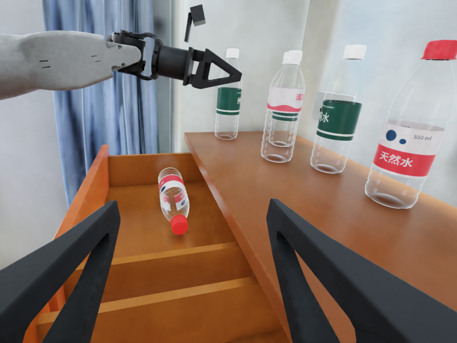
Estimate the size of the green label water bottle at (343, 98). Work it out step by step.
Physical size: about 20.3 cm
Edge pixels: (323, 172), (354, 58)
Size in the image = sqrt((354 - 323)^2 + (172 - 58)^2) = 118 px
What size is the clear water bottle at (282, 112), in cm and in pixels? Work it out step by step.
Physical size: about 19.0 cm
Edge pixels: (273, 161), (291, 64)
Size in the image = sqrt((291 - 273)^2 + (161 - 64)^2) = 99 px
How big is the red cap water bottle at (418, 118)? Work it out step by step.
Physical size: about 19.9 cm
Edge pixels: (385, 205), (441, 59)
Size in the image = sqrt((441 - 385)^2 + (205 - 59)^2) = 156 px
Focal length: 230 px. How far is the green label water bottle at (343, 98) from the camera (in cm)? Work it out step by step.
Depth = focal length * physical size / size in the image = 230 * 20.3 / 118 = 39.6 cm
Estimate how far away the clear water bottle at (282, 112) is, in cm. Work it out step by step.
Depth = focal length * physical size / size in the image = 230 * 19.0 / 99 = 44.1 cm
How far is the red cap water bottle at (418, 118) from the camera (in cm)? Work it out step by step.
Depth = focal length * physical size / size in the image = 230 * 19.9 / 156 = 29.3 cm
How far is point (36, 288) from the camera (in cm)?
5.8
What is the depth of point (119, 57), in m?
0.405
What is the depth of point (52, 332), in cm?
8.2
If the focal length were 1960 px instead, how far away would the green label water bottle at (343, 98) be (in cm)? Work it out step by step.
Depth = focal length * physical size / size in the image = 1960 * 20.3 / 118 = 337.2 cm
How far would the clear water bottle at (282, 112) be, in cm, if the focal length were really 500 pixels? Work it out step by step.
Depth = focal length * physical size / size in the image = 500 * 19.0 / 99 = 96.0 cm
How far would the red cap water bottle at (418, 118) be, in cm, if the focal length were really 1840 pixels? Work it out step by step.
Depth = focal length * physical size / size in the image = 1840 * 19.9 / 156 = 234.7 cm
